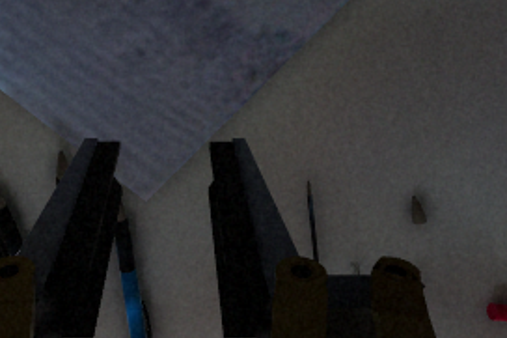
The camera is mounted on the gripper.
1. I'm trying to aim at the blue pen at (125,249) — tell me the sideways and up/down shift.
left: 2.8 cm, down: 11.3 cm
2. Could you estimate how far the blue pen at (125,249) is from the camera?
32.9 cm
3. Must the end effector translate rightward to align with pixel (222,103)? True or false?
true
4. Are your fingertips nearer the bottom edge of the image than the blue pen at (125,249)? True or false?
false
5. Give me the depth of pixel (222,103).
30.1 cm
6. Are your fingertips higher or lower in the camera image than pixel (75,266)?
higher
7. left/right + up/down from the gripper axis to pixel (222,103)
right: 3.0 cm, down: 2.0 cm
